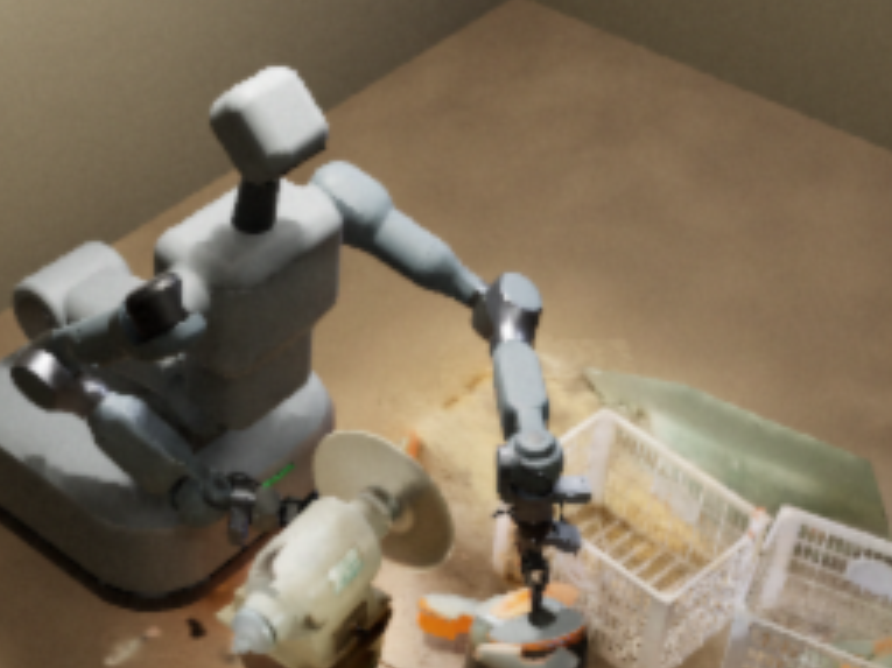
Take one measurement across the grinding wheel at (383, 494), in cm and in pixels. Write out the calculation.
Physical size ≈ 26.7 cm
Endpoints: (329, 436), (445, 559)
Size in pixels = √((445 − 329)² + (559 − 436)²) = 169 px
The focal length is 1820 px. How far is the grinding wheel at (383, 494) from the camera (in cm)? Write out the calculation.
Distance from the camera = focal length × physical size / size in pixels = 1820 × 26.7 / 169 = 287.5 cm
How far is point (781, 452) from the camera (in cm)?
336.1
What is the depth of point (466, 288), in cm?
313.1
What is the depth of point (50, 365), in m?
3.107
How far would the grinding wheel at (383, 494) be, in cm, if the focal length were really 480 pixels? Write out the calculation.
Distance from the camera = focal length × physical size / size in pixels = 480 × 26.7 / 169 = 75.8 cm
